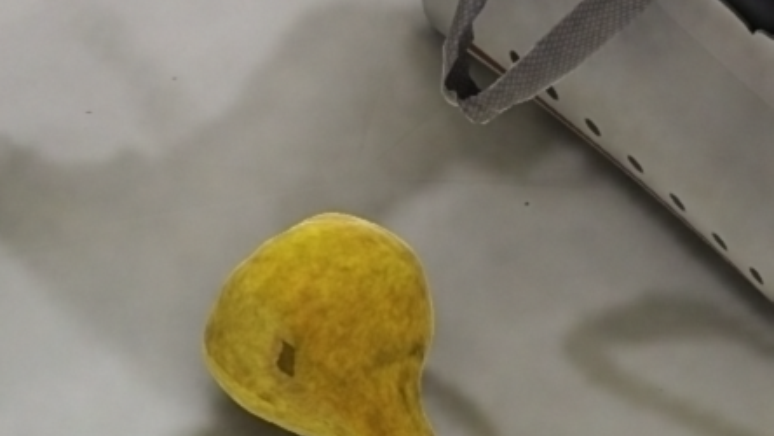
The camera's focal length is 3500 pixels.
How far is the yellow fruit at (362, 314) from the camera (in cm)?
111.4
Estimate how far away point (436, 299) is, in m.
1.178
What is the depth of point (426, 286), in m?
1.115
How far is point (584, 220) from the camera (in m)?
1.205
